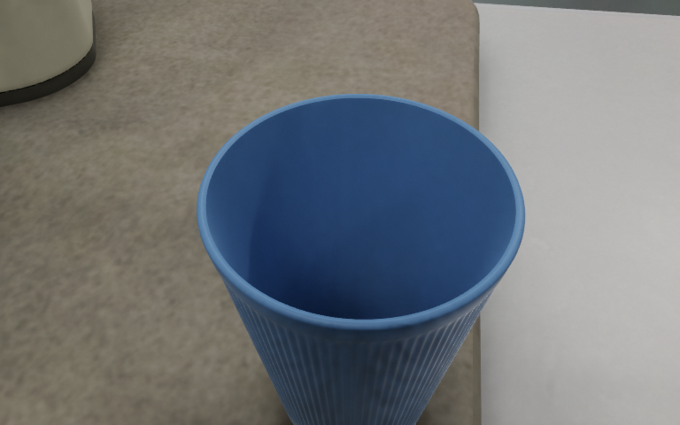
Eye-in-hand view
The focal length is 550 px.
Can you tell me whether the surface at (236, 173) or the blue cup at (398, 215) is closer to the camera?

The surface at (236, 173) sits closer.

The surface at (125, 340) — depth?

Approximately 23.4 cm.

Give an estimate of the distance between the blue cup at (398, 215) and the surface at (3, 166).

About 24.4 cm apart.

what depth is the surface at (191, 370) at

Approximately 22.5 cm.

